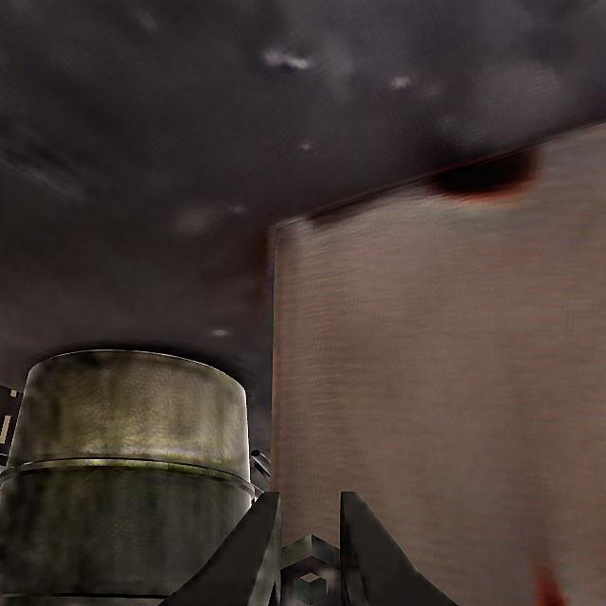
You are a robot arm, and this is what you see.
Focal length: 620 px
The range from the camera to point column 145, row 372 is 16.6 in.
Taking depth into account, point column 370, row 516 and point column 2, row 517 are 14.7 in apart.
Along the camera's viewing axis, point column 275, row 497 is 4.1 in out.
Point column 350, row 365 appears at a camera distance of 10.6 in.
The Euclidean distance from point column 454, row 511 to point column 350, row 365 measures 2.9 in.
